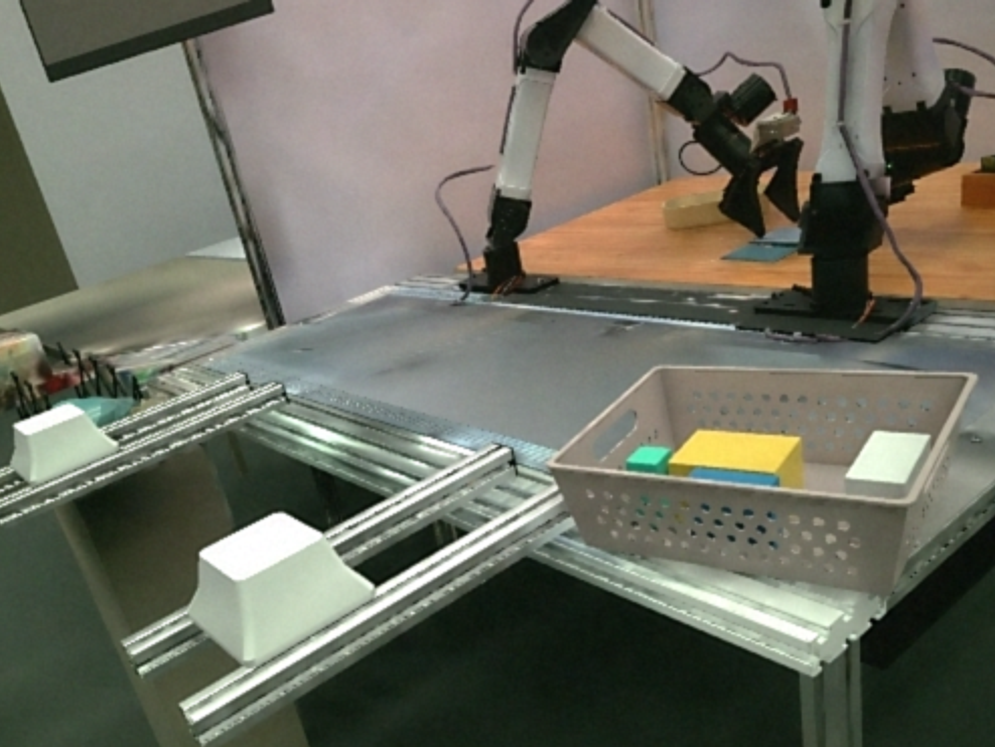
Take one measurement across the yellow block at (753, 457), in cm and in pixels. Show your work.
Actual size ≈ 9.4 cm
Opposite edges: (679, 450), (803, 463)
Size in pixels = sqrt((803 - 679)^2 + (463 - 450)^2) = 125 px
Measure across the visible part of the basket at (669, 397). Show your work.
Actual size ≈ 27.4 cm
Opposite edges: (550, 471), (942, 484)
Size in pixels = sqrt((942 - 550)^2 + (484 - 471)^2) = 392 px
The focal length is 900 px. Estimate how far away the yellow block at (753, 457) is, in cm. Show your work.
Distance = focal length * actual size / size in pixels = 900 * 9.4 / 125 = 67.7 cm
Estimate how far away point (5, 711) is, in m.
2.140
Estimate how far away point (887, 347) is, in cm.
97.1
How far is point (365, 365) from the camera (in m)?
1.342
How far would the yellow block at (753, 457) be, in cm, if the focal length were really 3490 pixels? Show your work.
Distance = focal length * actual size / size in pixels = 3490 * 9.4 / 125 = 262.4 cm
